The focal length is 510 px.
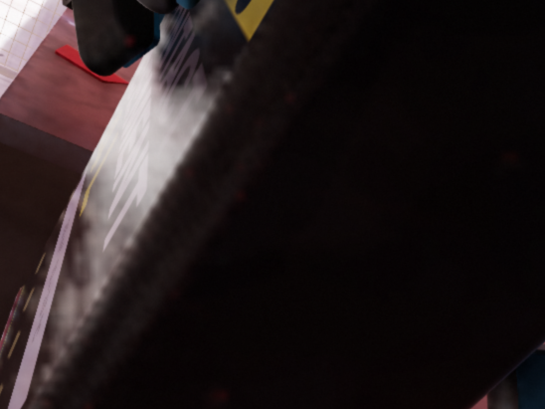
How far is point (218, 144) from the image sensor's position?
0.082 meters

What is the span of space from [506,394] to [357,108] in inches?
3.77

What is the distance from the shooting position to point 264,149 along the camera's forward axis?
80mm

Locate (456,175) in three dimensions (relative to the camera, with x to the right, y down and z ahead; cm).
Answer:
(3.2, -0.5, 8.9)

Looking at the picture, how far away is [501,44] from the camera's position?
7.9cm

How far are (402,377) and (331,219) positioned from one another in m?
0.047

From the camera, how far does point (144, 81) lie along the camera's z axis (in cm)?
17.6

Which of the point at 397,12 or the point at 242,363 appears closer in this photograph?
the point at 397,12

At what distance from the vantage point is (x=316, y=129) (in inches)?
3.15

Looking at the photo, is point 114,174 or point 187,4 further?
point 114,174

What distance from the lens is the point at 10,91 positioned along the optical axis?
561 millimetres

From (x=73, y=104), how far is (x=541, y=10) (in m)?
0.622

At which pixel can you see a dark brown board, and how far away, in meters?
(23, 141), 0.446 meters

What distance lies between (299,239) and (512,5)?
4.8 centimetres

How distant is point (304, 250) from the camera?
0.091m

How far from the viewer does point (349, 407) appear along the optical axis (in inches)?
4.54

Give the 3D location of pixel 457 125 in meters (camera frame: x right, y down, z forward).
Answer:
(0.030, -0.013, 0.085)

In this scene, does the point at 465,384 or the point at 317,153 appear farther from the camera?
the point at 465,384
